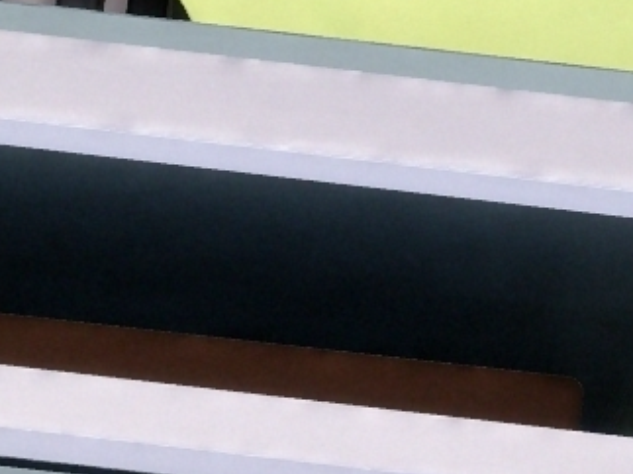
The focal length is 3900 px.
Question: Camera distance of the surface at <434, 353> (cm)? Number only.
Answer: 51.6

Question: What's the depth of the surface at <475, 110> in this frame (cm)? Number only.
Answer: 25.6

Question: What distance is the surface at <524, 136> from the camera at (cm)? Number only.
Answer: 25.6

